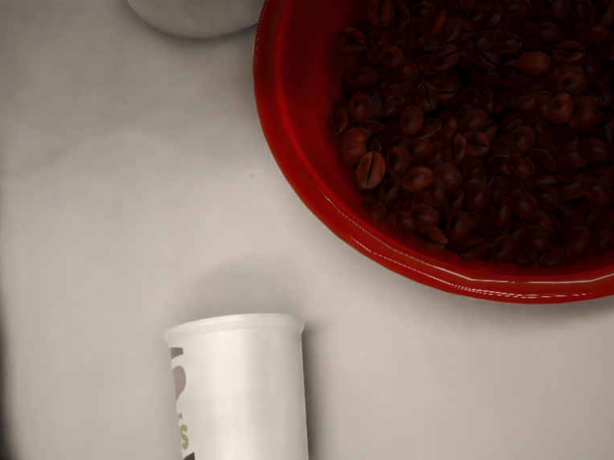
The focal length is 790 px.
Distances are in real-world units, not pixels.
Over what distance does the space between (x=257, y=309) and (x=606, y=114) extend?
0.450ft

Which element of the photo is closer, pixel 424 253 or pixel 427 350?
pixel 424 253

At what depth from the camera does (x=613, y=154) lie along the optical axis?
25.8 centimetres

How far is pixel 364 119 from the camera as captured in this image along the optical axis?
0.27 metres

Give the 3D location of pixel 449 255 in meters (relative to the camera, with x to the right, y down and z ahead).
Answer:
(0.045, 0.008, 0.252)

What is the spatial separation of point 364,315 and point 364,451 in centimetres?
4.6

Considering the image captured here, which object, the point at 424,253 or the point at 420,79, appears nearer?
the point at 424,253

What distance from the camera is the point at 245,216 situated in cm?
29.4

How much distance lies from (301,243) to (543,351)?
9.1cm

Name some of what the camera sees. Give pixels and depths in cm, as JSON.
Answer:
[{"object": "white container", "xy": [235, 358], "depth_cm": 23.4}]

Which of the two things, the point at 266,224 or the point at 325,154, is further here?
the point at 266,224

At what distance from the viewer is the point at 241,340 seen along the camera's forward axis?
0.772 feet

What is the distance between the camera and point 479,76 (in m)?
0.28

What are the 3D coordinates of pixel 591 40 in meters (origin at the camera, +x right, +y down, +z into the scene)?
(0.095, -0.064, 0.265)

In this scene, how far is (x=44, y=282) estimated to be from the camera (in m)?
0.30

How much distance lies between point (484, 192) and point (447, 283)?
5.1 centimetres

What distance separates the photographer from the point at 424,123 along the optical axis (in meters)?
0.27

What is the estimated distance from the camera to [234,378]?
0.23 m
